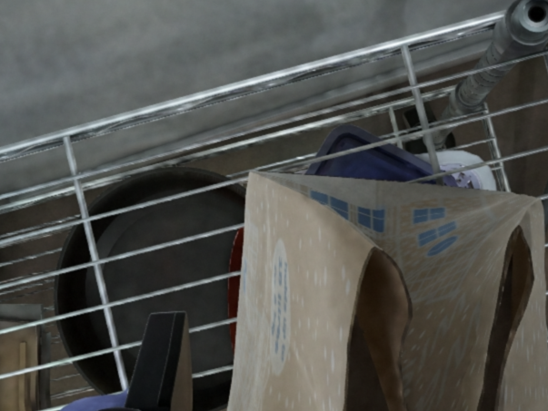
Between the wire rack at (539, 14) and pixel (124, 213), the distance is 19.4 inches.
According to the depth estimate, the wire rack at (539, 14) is 19.5 inches from the camera.
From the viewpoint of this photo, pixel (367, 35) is 42.6 inches away.
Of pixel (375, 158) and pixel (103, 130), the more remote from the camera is pixel (375, 158).
